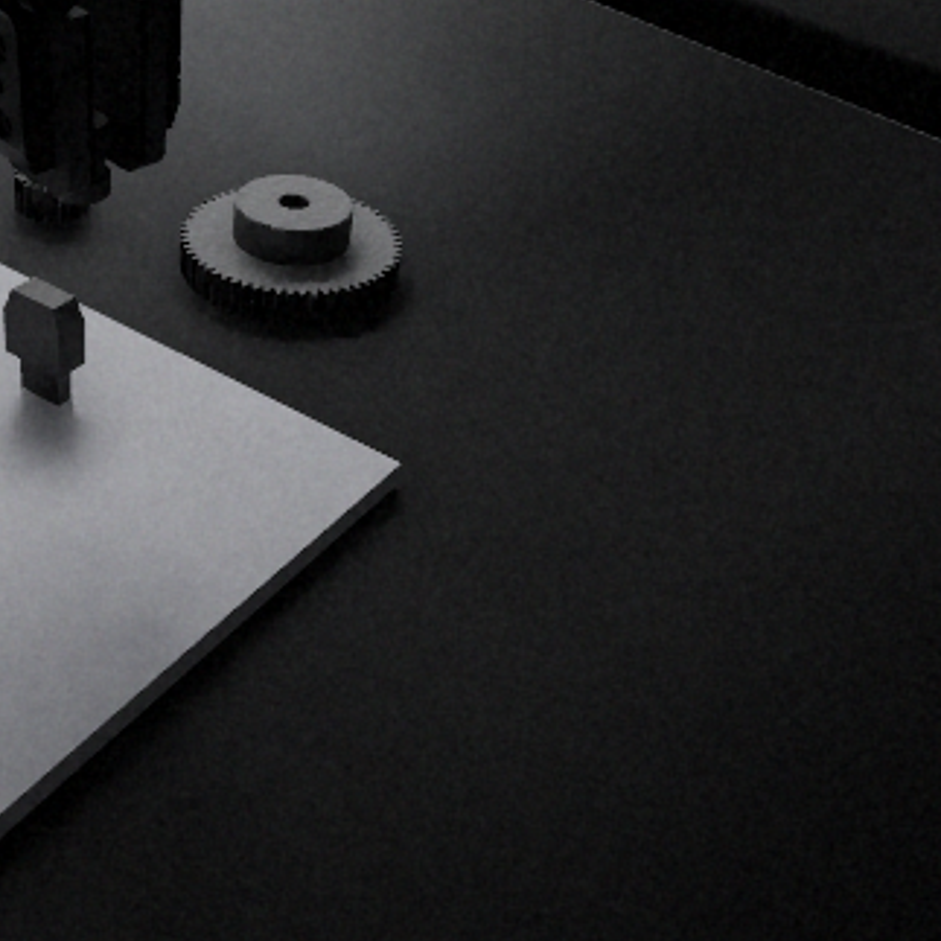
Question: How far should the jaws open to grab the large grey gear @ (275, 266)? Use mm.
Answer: 61

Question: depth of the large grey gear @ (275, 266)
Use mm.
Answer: 376

